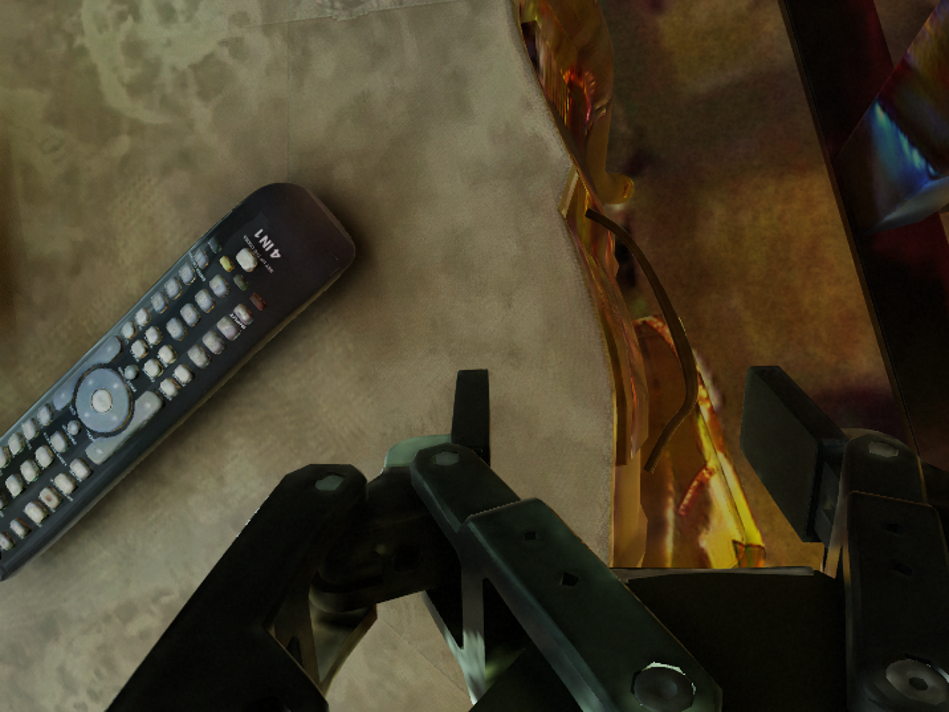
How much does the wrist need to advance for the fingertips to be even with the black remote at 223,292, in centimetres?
11.2
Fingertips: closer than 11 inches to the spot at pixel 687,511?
no
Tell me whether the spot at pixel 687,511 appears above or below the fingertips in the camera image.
below
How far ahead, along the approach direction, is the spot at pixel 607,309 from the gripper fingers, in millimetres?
151
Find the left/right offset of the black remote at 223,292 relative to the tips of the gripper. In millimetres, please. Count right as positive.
-128
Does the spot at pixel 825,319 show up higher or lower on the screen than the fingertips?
higher
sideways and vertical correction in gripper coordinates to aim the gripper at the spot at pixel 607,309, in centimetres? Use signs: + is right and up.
(2.5, -3.0)
